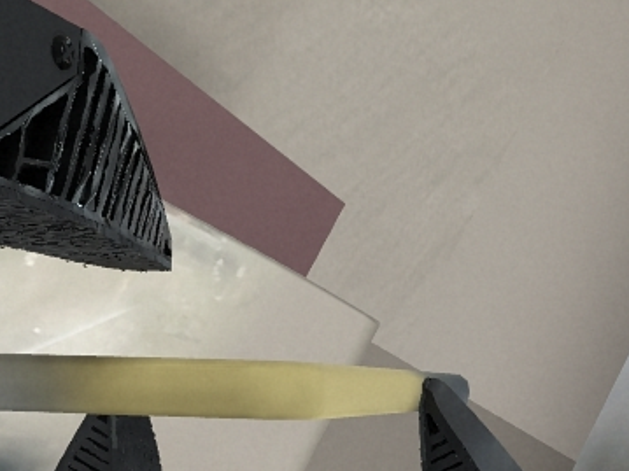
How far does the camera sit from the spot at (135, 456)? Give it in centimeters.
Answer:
27.9 centimeters
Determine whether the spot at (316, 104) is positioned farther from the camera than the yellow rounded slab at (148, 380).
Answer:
yes
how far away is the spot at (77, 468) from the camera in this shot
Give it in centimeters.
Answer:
27.4 centimeters
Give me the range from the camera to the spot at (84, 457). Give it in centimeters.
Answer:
27.3 centimeters
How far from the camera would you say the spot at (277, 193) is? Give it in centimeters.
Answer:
146.9 centimeters
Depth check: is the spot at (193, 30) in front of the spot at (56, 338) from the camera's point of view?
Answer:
no
